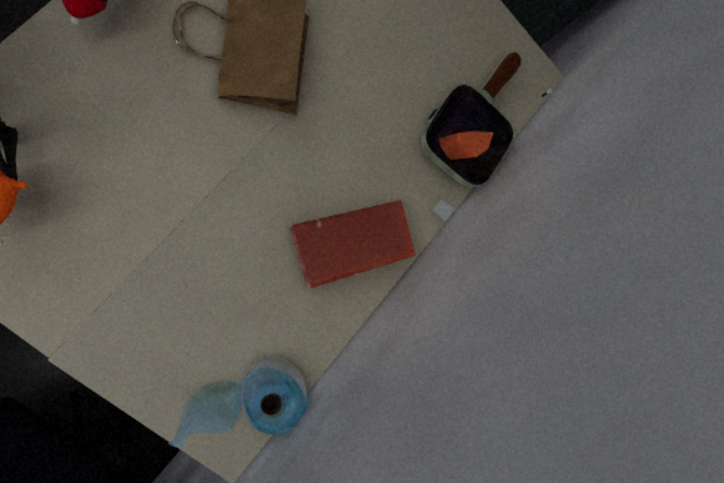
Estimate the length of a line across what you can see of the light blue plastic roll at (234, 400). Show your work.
Real size ≈ 22.4 cm
Opposite edges: (183, 407), (305, 391)
Size in the image = √((305 − 183)² + (407 − 391)²) = 123 px
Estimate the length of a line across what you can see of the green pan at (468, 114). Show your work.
Real size ≈ 17.6 cm
Opposite edges: (449, 92), (514, 135)
Size in the image = √((514 − 449)² + (135 − 92)²) = 78 px
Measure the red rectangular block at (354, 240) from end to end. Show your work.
Real size ≈ 23.4 cm
Opposite edges: (298, 257), (407, 226)
Size in the image = √((407 − 298)² + (257 − 226)²) = 113 px
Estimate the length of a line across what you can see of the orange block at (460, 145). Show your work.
Real size ≈ 10.0 cm
Opposite edges: (442, 148), (490, 141)
Size in the image = √((490 − 442)² + (148 − 141)²) = 49 px
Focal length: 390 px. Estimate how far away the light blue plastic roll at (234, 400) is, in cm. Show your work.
Distance from the camera = focal length × real size / size in the image = 390 × 22.4 / 123 = 71.0 cm
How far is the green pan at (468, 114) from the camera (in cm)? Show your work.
Distance from the camera = focal length × real size / size in the image = 390 × 17.6 / 78 = 88.0 cm
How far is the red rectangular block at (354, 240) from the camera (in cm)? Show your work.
Distance from the camera = focal length × real size / size in the image = 390 × 23.4 / 113 = 80.8 cm
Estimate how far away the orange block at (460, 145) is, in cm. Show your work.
Distance from the camera = focal length × real size / size in the image = 390 × 10.0 / 49 = 79.6 cm
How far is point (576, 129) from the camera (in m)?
0.683
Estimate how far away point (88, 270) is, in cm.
69.2
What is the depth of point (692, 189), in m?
0.368
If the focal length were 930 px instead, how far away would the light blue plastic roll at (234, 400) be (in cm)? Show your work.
Distance from the camera = focal length × real size / size in the image = 930 × 22.4 / 123 = 169.4 cm
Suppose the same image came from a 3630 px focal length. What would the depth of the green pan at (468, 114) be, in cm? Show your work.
Distance from the camera = focal length × real size / size in the image = 3630 × 17.6 / 78 = 819.1 cm
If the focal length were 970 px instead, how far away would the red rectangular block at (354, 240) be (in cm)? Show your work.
Distance from the camera = focal length × real size / size in the image = 970 × 23.4 / 113 = 200.9 cm
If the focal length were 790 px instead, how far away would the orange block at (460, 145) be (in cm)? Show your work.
Distance from the camera = focal length × real size / size in the image = 790 × 10.0 / 49 = 161.2 cm
